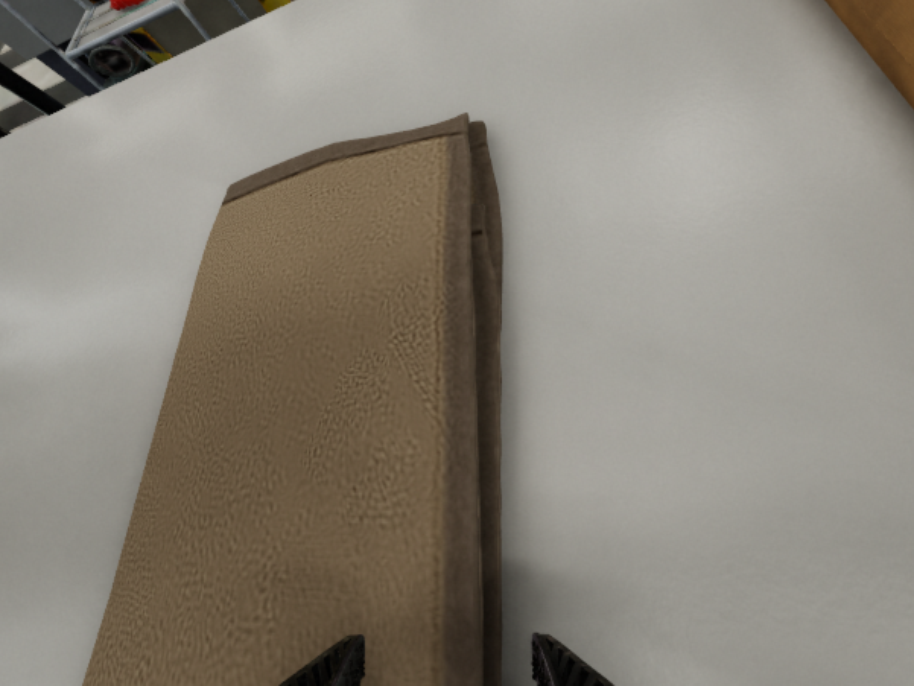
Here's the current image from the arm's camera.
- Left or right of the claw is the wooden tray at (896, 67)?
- right
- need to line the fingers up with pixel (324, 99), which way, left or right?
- left
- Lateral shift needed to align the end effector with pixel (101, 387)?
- left: 203 millimetres
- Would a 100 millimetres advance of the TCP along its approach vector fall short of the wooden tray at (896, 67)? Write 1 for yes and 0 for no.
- 0
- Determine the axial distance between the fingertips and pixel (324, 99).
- ~176 millimetres
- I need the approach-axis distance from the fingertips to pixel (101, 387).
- ~113 millimetres
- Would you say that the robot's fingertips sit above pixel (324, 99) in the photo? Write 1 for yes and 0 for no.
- 0
